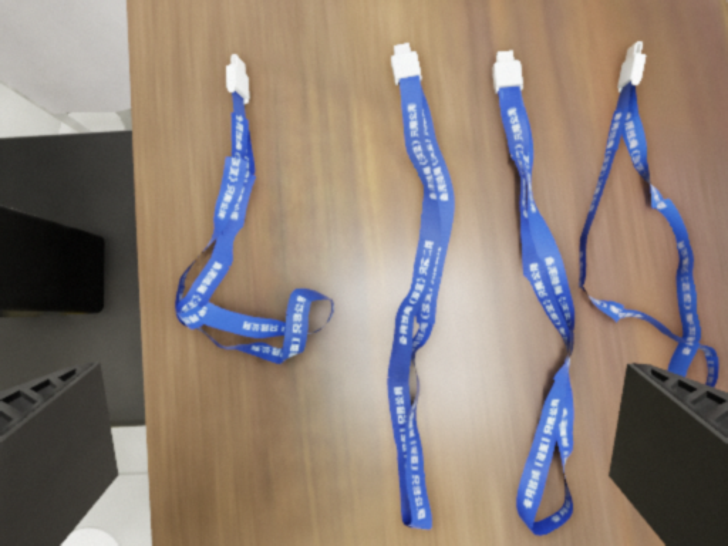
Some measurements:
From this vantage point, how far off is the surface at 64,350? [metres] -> 0.833
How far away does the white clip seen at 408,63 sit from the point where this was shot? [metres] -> 0.428
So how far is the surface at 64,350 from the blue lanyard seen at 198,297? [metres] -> 0.599
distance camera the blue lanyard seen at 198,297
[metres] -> 0.412
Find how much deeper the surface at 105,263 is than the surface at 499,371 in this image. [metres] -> 0.444
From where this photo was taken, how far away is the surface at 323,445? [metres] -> 0.401
